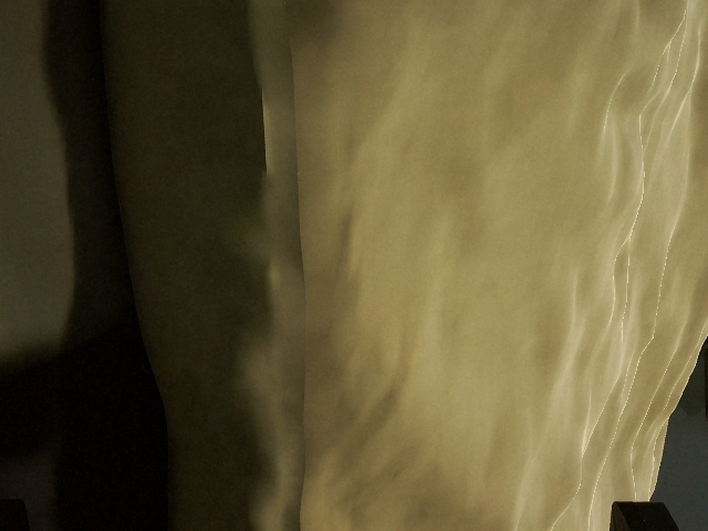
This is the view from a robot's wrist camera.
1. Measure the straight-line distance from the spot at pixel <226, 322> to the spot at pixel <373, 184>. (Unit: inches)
That's roughly 1.2 inches.
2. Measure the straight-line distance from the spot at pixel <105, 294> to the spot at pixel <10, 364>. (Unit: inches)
That's roughly 0.7 inches.
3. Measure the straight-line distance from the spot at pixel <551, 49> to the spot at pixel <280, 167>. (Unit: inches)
That's roughly 1.9 inches.
